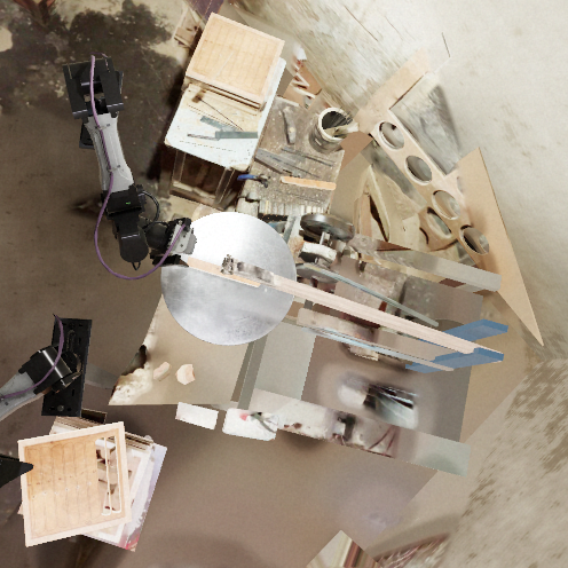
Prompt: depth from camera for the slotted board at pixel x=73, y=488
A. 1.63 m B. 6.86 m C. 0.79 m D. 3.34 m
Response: A

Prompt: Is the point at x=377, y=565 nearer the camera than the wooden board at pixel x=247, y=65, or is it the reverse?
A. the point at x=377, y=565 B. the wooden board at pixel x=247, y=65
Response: B

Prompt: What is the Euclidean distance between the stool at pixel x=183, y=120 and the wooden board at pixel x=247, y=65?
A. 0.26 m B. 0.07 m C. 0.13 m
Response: A

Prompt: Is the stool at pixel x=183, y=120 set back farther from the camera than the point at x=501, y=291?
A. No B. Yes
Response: A

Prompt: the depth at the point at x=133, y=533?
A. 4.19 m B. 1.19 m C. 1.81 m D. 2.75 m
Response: C

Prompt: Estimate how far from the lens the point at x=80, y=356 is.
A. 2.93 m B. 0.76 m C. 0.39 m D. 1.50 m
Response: D

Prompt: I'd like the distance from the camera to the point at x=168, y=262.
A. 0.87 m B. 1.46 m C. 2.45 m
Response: B

